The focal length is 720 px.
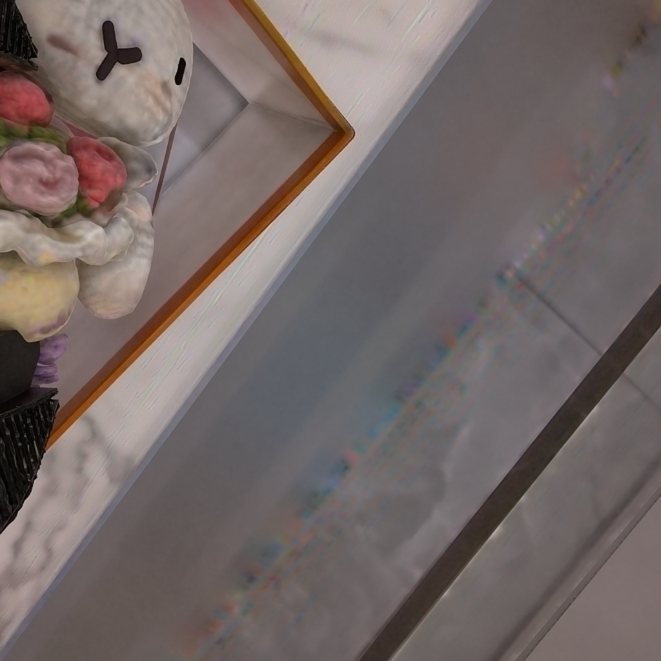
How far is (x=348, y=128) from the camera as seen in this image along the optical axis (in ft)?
0.729

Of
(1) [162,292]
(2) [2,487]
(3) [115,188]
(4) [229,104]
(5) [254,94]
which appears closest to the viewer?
(2) [2,487]

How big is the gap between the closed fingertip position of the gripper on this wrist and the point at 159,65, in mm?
57

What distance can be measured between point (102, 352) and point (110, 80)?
9.2cm

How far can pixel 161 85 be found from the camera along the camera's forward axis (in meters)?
0.193

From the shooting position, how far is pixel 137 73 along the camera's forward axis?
18.5cm

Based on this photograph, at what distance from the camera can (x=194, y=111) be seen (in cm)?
31.2

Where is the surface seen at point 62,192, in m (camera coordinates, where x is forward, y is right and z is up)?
(0.157, -0.058, 0.030)

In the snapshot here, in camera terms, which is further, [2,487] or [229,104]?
[229,104]

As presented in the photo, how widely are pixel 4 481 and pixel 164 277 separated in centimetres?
10.5

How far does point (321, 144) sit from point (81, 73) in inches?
3.07

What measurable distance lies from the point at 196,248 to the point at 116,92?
0.228 ft

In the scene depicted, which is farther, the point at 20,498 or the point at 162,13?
the point at 162,13

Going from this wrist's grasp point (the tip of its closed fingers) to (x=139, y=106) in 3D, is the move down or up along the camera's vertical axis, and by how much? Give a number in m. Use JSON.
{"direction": "up", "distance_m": 0.033}

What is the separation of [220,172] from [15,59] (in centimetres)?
12.5

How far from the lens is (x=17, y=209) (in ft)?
0.510

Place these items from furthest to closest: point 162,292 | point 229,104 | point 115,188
point 229,104 > point 162,292 > point 115,188

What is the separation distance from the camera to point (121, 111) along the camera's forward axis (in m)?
0.188

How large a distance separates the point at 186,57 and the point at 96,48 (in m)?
0.031

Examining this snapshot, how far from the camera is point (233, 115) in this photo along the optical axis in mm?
318

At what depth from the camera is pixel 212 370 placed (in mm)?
363

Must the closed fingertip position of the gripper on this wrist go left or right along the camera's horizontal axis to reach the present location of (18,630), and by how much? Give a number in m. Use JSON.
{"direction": "left", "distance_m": 0.082}

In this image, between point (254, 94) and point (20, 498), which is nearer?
point (20, 498)

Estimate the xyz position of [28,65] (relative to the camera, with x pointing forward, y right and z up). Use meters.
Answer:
(0.165, -0.069, 0.061)

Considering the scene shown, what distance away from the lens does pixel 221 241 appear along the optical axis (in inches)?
9.19

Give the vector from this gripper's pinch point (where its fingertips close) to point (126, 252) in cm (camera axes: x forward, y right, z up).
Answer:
(0.1, 2.6, -0.5)

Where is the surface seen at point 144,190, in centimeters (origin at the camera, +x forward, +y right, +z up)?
(31.5, -8.1, 6.1)
